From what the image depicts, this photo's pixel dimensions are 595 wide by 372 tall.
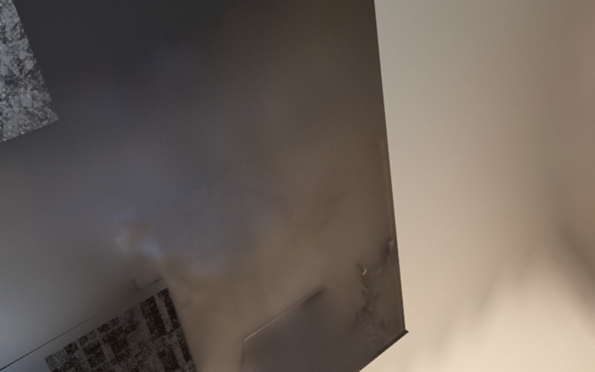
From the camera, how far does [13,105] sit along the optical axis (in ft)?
4.15

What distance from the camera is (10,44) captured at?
4.023ft

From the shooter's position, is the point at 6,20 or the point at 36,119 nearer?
the point at 6,20

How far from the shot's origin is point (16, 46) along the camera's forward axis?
1234 millimetres

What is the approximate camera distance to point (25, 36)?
123.9 centimetres

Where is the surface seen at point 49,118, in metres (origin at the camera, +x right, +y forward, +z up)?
(-0.553, 1.320, 0.151)

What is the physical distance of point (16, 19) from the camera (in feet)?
4.00

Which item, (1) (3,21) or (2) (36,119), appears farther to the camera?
(2) (36,119)

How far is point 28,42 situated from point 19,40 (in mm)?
17

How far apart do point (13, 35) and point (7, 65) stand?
0.209ft

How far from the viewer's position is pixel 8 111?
4.143ft

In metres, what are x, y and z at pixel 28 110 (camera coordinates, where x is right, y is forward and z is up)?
(-0.585, 1.287, 0.164)

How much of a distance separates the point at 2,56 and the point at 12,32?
0.06 metres

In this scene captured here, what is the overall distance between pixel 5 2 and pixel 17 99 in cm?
19.8

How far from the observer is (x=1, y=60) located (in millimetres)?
1225

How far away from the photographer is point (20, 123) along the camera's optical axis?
128.6 centimetres

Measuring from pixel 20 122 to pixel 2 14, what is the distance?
0.745 ft

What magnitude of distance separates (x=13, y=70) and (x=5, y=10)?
0.396 feet

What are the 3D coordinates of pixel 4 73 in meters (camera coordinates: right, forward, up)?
(-0.611, 1.235, 0.235)

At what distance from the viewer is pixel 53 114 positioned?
52.08 inches
